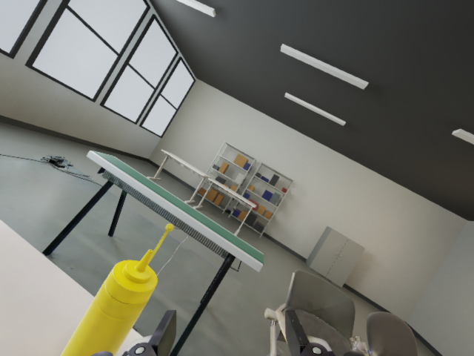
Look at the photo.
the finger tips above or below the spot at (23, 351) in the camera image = above
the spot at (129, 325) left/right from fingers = 13.3 centimeters to the left
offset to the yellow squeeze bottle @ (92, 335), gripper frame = 16.8 centimeters to the left / 7.2 centimeters down / 7.4 centimeters forward
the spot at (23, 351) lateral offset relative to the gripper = 28.3 centimeters to the left
